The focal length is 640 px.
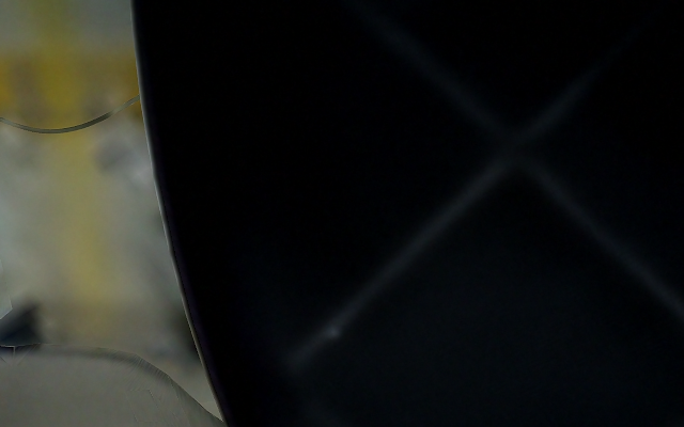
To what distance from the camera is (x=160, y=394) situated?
25.37 inches

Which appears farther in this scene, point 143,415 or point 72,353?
point 72,353

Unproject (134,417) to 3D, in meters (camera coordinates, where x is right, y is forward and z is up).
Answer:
(-0.237, 0.730, -0.233)

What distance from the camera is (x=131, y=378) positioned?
766 mm

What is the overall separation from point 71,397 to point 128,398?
160 mm

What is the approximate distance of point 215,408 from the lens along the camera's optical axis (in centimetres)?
103.0

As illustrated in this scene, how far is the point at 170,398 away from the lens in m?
0.616

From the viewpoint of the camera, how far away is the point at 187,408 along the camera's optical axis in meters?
0.554

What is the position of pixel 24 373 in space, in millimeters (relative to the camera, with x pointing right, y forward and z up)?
(-446, 899, -224)

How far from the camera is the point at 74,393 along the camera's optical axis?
0.855m

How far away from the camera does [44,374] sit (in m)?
0.902

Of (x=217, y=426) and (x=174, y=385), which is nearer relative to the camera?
(x=217, y=426)

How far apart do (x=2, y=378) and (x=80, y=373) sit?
0.390 ft

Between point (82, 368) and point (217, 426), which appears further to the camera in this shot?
point (82, 368)

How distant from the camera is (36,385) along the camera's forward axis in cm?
88.8

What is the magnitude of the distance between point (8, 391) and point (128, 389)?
25.9 cm

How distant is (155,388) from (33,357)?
0.364m

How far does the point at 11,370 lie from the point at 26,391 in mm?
40

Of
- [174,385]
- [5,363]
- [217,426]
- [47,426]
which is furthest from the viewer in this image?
[5,363]

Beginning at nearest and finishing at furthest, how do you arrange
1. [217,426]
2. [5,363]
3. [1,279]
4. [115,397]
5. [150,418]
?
[217,426], [150,418], [115,397], [5,363], [1,279]

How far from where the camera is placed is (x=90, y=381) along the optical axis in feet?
2.780

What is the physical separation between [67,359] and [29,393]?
6.5 centimetres

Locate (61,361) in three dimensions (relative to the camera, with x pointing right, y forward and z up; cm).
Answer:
(-39.6, 90.6, -20.9)
